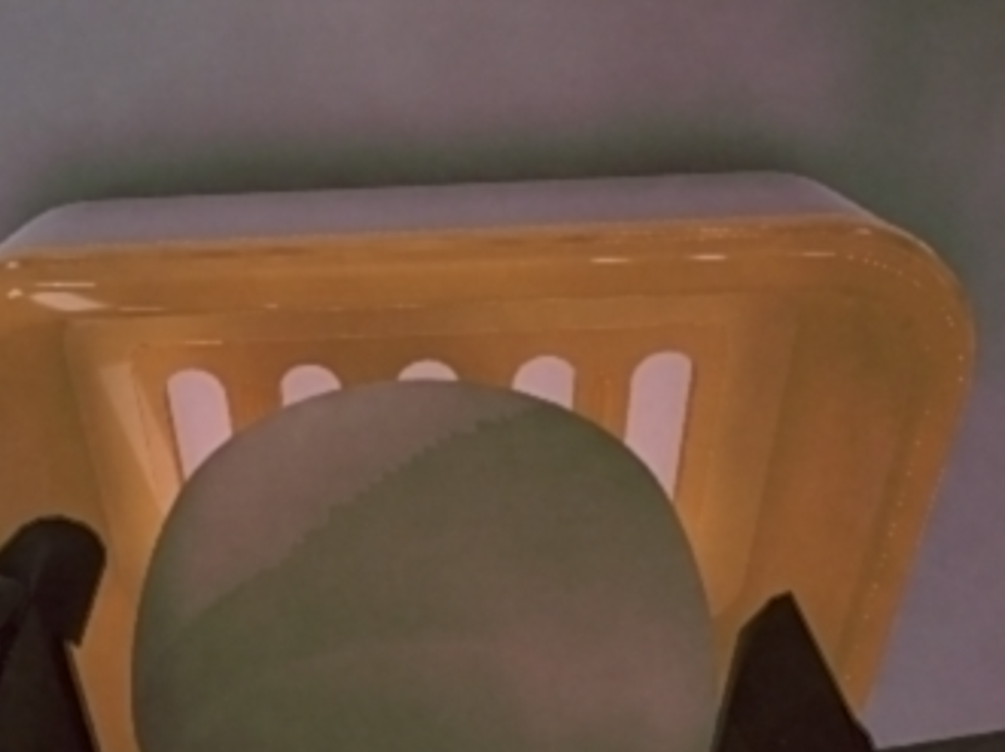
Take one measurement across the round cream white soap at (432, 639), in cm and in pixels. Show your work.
True span ≈ 5.9 cm
Edges: (134, 639), (714, 639)
Span in the image = 714 − 134 = 580 px
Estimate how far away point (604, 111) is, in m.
0.14
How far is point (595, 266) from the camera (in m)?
0.12
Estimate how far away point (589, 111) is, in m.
0.14
